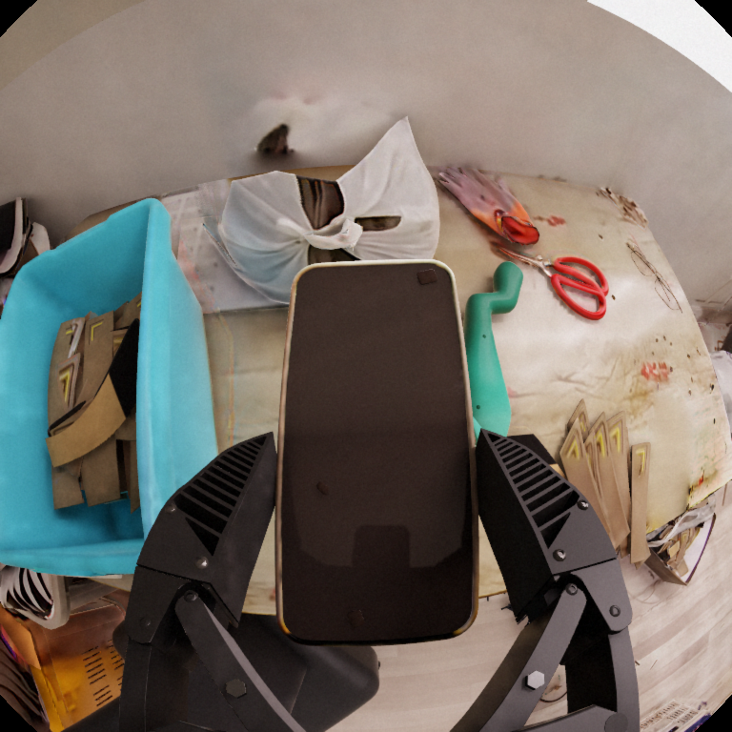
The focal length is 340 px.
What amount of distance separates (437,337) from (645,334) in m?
0.464

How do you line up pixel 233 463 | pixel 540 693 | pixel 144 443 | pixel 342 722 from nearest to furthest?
pixel 540 693, pixel 233 463, pixel 144 443, pixel 342 722

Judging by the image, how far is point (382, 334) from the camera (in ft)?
0.458

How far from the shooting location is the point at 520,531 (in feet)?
0.265

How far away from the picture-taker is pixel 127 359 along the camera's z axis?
257mm

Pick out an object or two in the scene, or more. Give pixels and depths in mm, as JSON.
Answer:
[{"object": "black phone", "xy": [368, 489], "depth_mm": 116}, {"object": "brown strap", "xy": [613, 499], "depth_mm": 297}]

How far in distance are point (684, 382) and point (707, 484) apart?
0.164 metres

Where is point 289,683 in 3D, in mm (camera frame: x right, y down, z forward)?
(-119, 493, 352)

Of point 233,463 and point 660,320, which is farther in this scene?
point 660,320

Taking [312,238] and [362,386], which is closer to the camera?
[362,386]

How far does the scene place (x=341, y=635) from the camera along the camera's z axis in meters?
0.095

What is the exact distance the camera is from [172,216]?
466mm

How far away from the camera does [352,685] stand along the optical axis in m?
0.432

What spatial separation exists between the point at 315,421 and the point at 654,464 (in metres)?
0.452

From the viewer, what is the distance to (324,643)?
0.093m

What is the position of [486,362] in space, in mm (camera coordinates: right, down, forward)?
(120, -3, 323)

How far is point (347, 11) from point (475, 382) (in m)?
0.476

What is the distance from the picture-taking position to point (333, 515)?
113mm
